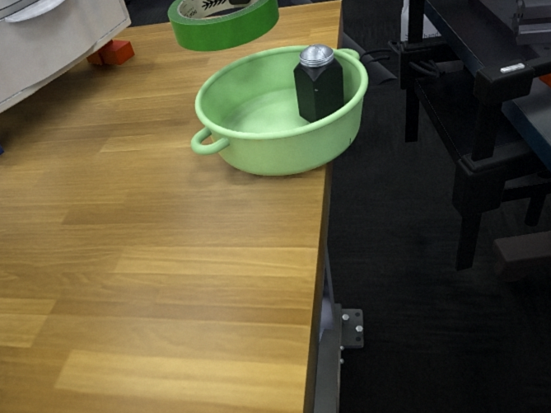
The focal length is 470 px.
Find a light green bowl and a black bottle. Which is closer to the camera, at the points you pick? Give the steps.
Light green bowl: pixel (254, 94), depth ≈ 50.2 cm
Black bottle: pixel (318, 102), depth ≈ 43.4 cm
Compare the depths: 43.4 < 50.2
Answer: black bottle
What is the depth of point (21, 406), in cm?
30.0
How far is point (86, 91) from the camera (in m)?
0.625
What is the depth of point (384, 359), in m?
1.037
